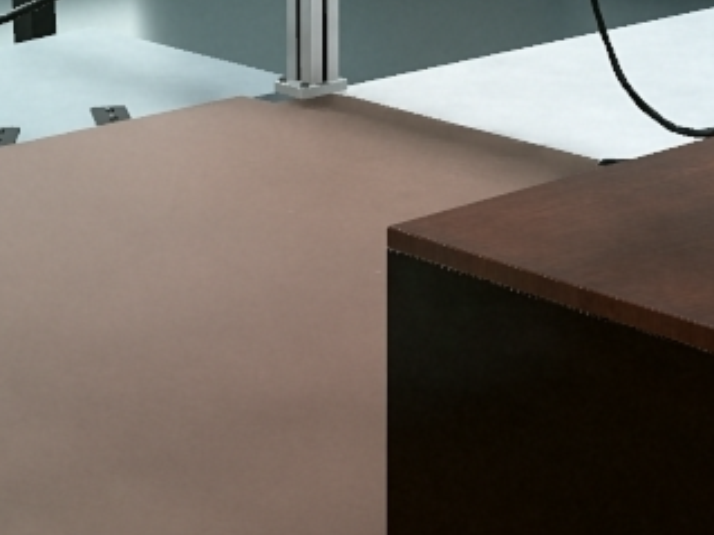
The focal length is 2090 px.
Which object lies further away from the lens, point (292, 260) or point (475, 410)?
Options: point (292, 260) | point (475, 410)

point (292, 260)

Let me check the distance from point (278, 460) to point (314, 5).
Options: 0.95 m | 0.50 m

0.95 m

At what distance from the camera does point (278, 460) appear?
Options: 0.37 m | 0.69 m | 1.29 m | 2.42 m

1.29 m

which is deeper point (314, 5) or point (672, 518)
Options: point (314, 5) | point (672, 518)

point (314, 5)

